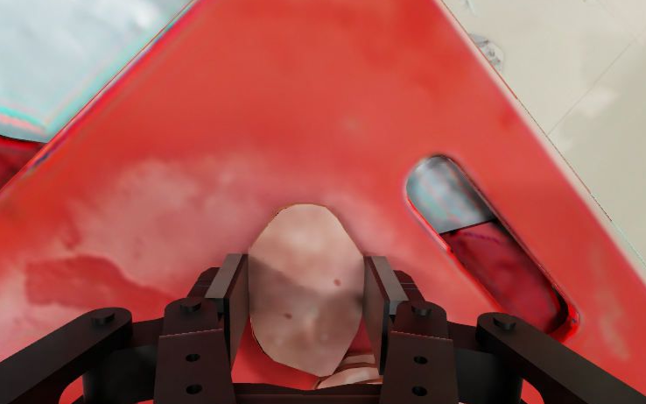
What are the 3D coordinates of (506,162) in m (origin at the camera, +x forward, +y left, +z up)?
(0.152, -0.062, 0.013)

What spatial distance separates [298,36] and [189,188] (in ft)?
0.201

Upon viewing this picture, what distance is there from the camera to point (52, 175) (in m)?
0.149

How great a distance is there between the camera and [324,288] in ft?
0.504

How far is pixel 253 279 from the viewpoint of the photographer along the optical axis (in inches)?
5.95

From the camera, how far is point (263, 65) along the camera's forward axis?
0.142 m

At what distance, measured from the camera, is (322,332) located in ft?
0.515

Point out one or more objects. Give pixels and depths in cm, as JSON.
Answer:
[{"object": "sausage slice", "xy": [319, 311], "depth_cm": 15.5}]

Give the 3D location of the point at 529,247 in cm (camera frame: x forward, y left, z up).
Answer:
(16.0, -7.3, -1.6)

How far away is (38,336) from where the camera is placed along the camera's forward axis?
0.532 feet

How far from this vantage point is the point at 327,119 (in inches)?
5.79

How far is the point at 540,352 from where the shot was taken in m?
0.094

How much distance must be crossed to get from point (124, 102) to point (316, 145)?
0.063m

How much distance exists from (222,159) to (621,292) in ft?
0.496

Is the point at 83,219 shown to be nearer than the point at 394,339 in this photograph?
No

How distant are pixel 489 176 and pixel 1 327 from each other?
7.12 inches

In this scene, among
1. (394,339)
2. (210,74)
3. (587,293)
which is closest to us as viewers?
(394,339)

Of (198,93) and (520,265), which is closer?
(198,93)
